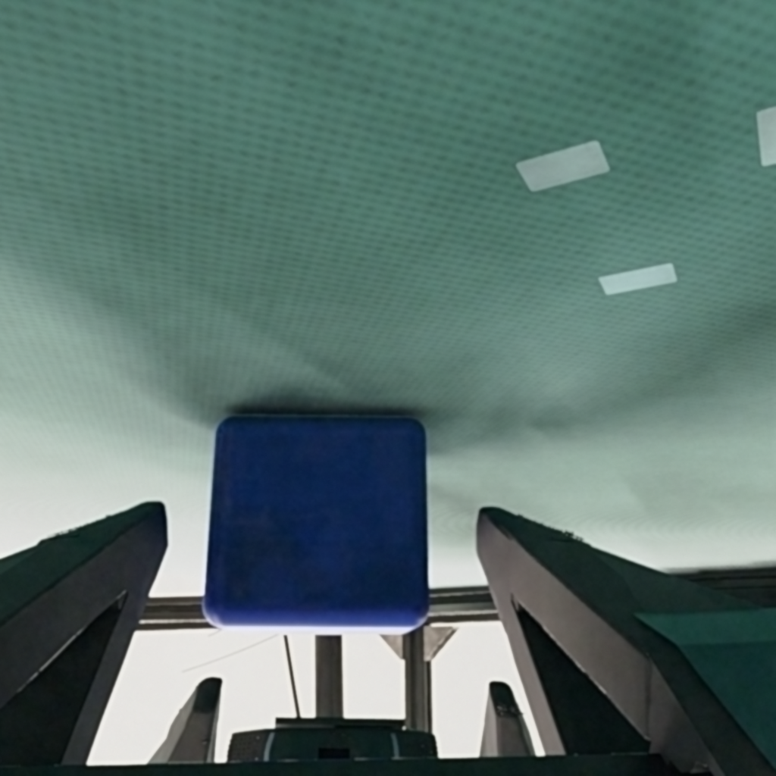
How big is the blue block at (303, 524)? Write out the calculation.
Actual size ≈ 4.0 cm
Edge pixels: (208, 524), (428, 524)
Size in pixels = 428 - 208 = 220 px
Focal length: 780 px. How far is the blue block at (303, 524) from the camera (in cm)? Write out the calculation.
Distance from the camera = focal length × actual size / size in pixels = 780 × 4.0 / 220 = 14.2 cm
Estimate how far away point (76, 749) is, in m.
0.118
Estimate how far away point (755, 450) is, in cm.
18.1
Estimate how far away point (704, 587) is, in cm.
10.9
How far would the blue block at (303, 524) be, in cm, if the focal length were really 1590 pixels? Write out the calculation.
Distance from the camera = focal length × actual size / size in pixels = 1590 × 4.0 / 220 = 28.9 cm
